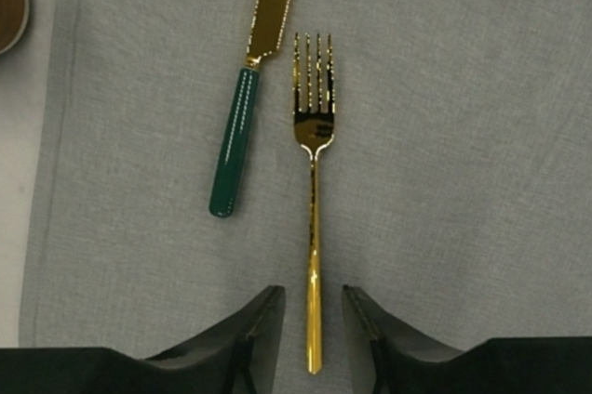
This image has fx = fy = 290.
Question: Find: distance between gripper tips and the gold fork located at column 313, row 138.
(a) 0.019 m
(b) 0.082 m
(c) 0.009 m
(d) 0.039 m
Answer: b

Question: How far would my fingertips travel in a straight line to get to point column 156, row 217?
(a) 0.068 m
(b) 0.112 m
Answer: b

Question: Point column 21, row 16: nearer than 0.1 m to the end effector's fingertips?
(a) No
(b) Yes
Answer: a

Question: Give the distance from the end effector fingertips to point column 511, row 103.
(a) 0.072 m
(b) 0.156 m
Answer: b

